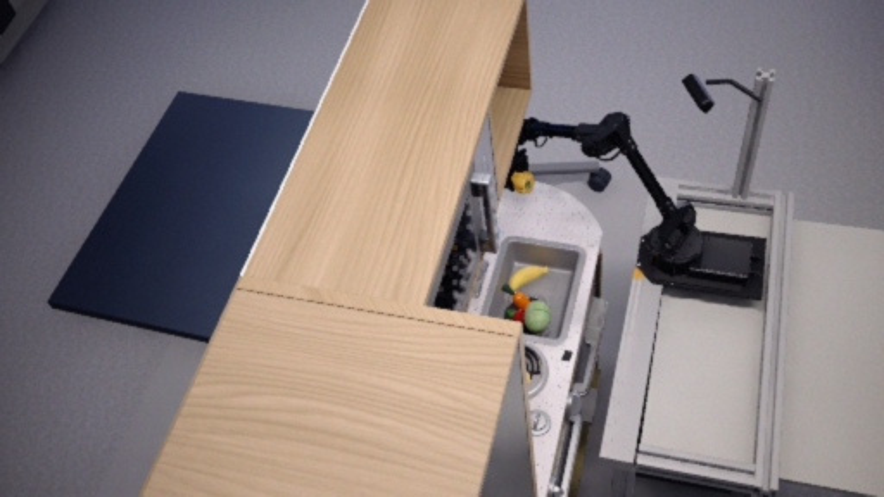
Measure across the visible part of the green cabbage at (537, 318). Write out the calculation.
Physical span ≈ 7.0 cm
Edge pixels: (537, 300), (537, 333)
Span in the image = 333 − 300 = 33 px
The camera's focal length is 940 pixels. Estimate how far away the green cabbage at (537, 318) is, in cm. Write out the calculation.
Distance from the camera = focal length × physical span / span in the image = 940 × 7.0 / 33 = 199.4 cm
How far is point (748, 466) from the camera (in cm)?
170.7
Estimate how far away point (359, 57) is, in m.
1.50
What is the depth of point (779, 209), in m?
2.03
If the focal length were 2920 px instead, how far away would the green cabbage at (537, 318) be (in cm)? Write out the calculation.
Distance from the camera = focal length × physical span / span in the image = 2920 × 7.0 / 33 = 619.4 cm
